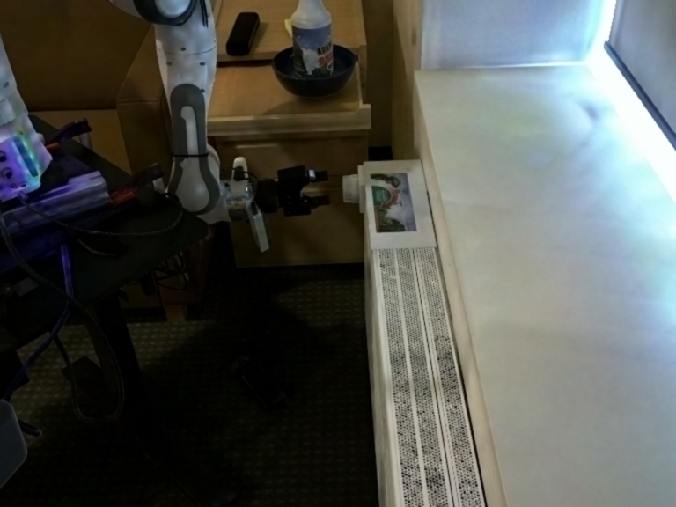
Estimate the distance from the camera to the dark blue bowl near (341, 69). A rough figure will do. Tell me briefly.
Close to 1.7 m.
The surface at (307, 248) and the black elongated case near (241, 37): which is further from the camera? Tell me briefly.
Looks like the surface at (307, 248).
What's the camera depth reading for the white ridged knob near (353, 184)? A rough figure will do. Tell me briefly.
About 1.6 m from the camera.
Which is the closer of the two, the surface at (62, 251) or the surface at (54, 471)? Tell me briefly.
The surface at (62, 251) is nearer.
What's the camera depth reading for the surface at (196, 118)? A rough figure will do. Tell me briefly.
Close to 1.4 m.
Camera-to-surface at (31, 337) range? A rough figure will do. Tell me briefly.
Around 1.1 m.
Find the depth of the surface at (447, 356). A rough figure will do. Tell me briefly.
That's 1.2 m.
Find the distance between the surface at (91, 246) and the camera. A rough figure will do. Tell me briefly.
Around 1.2 m.
